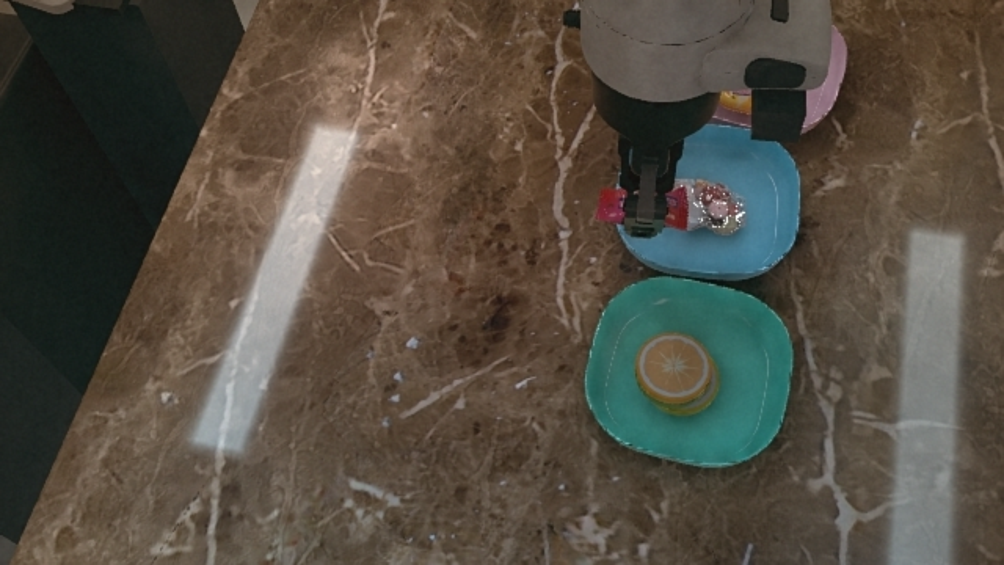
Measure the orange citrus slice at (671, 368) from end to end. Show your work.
Physical size ≈ 5.0 cm
Edge pixels: (635, 368), (711, 368)
Size in the image = 711 - 635 = 76 px
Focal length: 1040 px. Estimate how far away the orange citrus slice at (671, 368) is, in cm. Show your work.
Depth = focal length × physical size / size in the image = 1040 × 5.0 / 76 = 68.4 cm
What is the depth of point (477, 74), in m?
0.872
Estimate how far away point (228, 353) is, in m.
0.752
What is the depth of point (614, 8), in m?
0.507
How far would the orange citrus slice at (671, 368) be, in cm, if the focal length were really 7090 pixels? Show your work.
Depth = focal length × physical size / size in the image = 7090 × 5.0 / 76 = 466.4 cm
